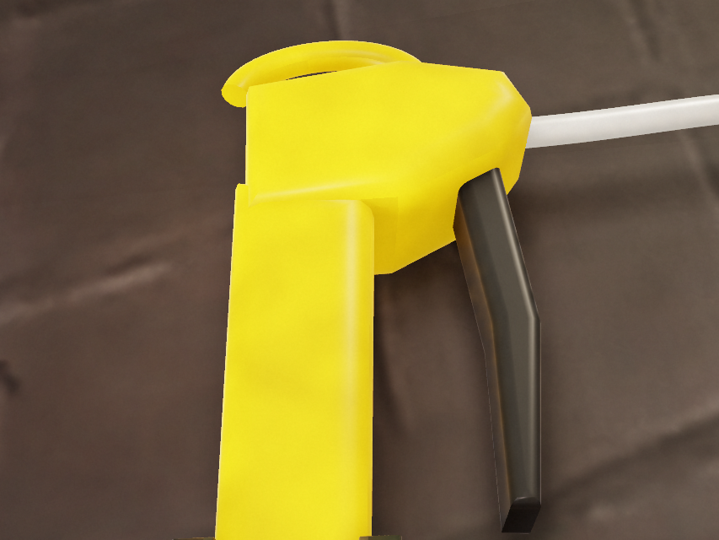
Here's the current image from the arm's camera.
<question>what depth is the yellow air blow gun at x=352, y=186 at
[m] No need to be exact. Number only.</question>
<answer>0.20</answer>
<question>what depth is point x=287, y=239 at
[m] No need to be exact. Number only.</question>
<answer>0.19</answer>
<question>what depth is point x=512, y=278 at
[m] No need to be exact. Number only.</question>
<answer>0.19</answer>
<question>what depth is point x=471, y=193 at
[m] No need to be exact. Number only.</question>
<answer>0.21</answer>
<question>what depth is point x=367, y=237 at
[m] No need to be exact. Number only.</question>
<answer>0.20</answer>
